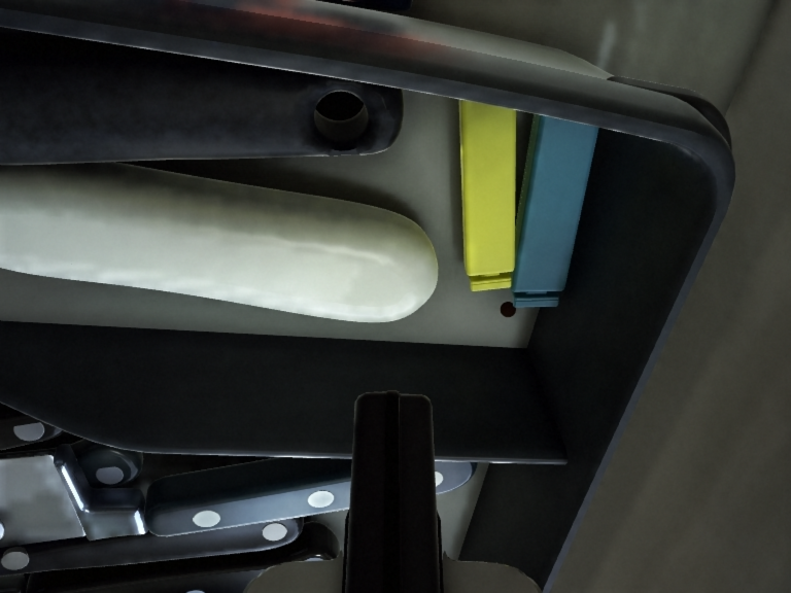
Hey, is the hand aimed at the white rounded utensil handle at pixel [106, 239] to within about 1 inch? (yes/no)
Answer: No.
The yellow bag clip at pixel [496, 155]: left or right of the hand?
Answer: Right.
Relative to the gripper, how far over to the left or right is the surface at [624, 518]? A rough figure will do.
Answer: 3 inches right.
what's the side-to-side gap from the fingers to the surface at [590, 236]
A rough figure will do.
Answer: 2 inches right.
